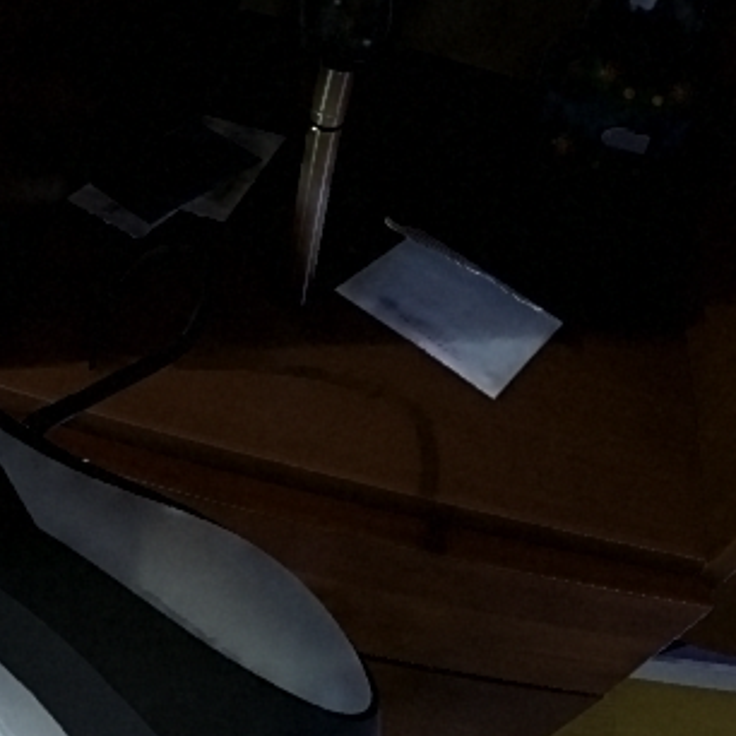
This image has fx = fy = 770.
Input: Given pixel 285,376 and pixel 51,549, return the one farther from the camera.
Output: pixel 285,376
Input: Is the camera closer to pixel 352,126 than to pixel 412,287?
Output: no
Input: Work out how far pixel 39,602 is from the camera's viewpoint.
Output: 11.1 cm
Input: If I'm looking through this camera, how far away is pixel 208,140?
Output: 41.8 cm
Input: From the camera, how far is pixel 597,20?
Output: 43.5 cm
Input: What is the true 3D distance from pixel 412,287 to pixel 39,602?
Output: 28.5 cm
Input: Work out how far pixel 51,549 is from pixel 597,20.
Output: 44.4 cm
